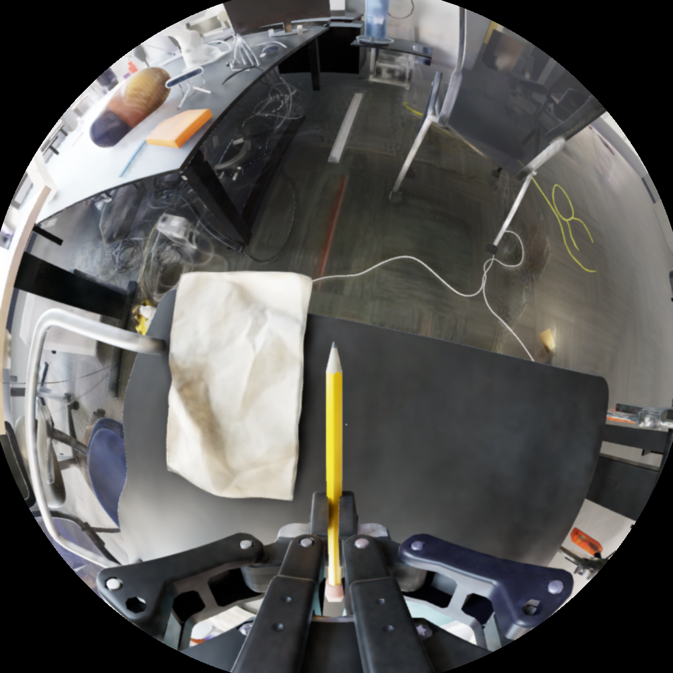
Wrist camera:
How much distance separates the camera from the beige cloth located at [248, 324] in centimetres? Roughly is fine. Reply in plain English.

That's 16 centimeters.

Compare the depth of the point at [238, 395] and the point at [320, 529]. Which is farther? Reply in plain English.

The more distant is the point at [238, 395].

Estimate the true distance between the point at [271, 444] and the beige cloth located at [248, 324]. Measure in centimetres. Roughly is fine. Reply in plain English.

Close to 8 centimeters.

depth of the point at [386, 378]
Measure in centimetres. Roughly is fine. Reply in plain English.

It's 16 centimeters away.

